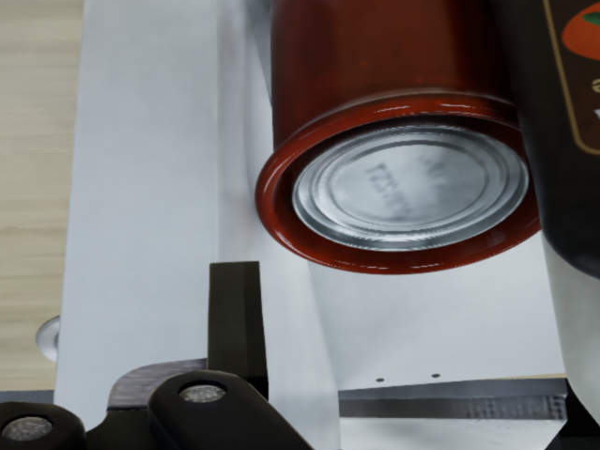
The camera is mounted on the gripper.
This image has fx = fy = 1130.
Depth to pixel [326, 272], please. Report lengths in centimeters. About 53.2 centimeters
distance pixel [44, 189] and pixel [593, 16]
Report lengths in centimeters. About 31.7 centimeters
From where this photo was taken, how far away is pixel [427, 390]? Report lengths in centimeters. About 92.3 centimeters
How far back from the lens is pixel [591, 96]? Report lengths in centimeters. About 27.1 centimeters
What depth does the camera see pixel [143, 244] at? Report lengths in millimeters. About 263 millimeters
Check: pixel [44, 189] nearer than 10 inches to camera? Nope
